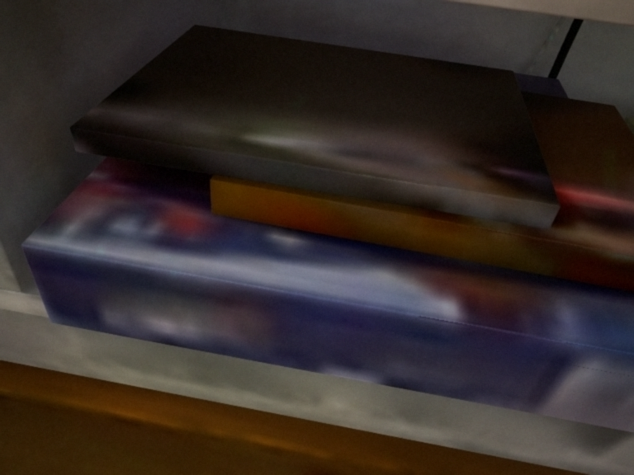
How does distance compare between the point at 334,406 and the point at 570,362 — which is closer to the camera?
the point at 570,362

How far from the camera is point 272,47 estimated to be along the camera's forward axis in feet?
0.950

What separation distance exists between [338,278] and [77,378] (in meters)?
0.281

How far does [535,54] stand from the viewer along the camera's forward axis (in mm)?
426

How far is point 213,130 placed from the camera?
0.209 meters

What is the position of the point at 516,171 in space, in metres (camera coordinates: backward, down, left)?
(-0.206, -0.027, -0.082)

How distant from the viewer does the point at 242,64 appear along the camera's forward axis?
266 millimetres

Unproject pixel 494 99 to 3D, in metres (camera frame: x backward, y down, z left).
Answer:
(-0.260, -0.072, -0.092)

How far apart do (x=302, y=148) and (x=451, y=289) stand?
8.1 cm

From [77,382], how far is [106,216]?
22.5 centimetres

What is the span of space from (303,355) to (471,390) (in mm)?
69

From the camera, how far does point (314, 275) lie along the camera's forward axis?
0.627 feet

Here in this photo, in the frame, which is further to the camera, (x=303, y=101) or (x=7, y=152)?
(x=303, y=101)

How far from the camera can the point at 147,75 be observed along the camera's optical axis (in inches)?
9.66

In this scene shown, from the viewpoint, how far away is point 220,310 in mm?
195

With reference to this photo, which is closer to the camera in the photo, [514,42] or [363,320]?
[363,320]

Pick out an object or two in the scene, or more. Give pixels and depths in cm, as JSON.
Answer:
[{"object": "blue board game box", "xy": [199, 319], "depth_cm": 20.1}, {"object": "dark book", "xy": [351, 134], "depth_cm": 21.8}]

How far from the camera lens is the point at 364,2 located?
42.2 cm
